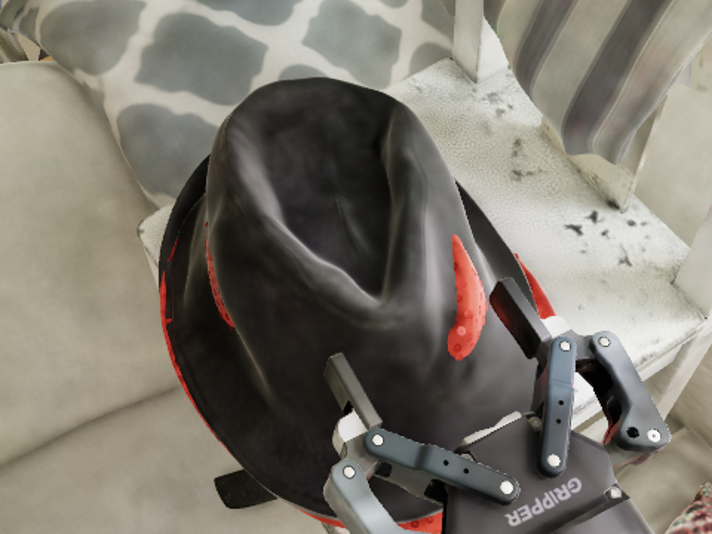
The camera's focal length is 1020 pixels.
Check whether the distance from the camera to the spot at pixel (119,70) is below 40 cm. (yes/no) no
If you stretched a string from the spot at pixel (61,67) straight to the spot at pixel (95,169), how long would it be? about 9.2 cm
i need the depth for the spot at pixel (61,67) about 86.1 cm
